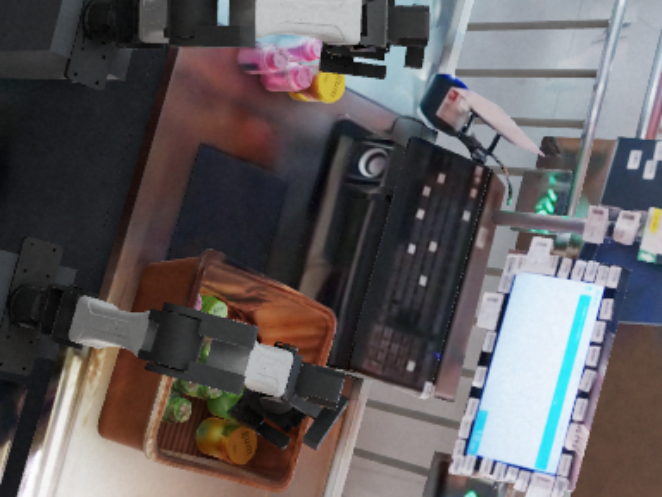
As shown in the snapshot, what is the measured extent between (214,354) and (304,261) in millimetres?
620

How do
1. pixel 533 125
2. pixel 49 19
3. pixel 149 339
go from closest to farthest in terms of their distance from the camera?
1. pixel 149 339
2. pixel 49 19
3. pixel 533 125

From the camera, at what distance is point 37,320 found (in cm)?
196.7

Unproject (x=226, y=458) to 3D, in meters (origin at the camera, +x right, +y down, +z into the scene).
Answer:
(-0.167, 0.336, 2.203)

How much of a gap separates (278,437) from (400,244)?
1.233ft

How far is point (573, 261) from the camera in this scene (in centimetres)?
212.5

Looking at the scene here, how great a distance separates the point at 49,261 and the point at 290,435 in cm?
48.1

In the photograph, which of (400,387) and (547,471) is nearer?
(547,471)

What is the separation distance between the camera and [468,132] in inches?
88.21

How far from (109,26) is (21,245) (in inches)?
13.60

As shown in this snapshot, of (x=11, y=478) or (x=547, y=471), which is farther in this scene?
(x=11, y=478)

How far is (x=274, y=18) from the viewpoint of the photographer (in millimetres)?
1732

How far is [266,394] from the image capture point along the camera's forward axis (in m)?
1.958

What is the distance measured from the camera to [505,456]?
211.3cm

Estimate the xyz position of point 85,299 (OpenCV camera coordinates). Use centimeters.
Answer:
(-34.2, 7.1, 191.1)

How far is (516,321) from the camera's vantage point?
2.169 m

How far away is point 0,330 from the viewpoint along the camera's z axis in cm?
199.6
